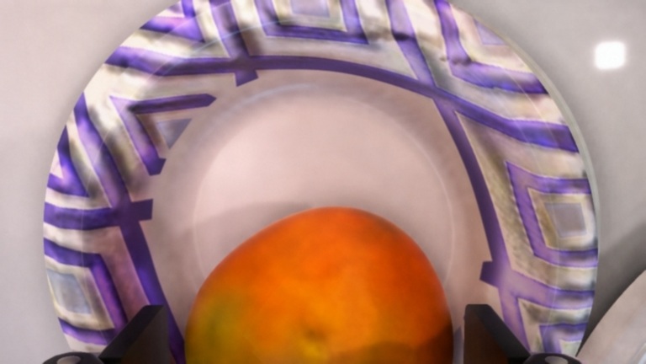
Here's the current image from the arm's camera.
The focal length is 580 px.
- the spot at pixel (373, 222) range from camera (mm): 145
- the spot at pixel (150, 71) depth estimate (mm): 150
- foreground pick, the spot at pixel (203, 117) vs the spot at pixel (257, 275): spot at pixel (257, 275)
- nearer the camera, the spot at pixel (256, 331) or the spot at pixel (488, 27): spot at pixel (256, 331)
- Distance (the spot at pixel (373, 222), the spot at pixel (150, 71)) (mm): 69
- measured depth of the spot at pixel (76, 254) (mm): 157
- Euclidean distance the spot at pixel (257, 275) to the spot at pixel (488, 27) (mm): 99
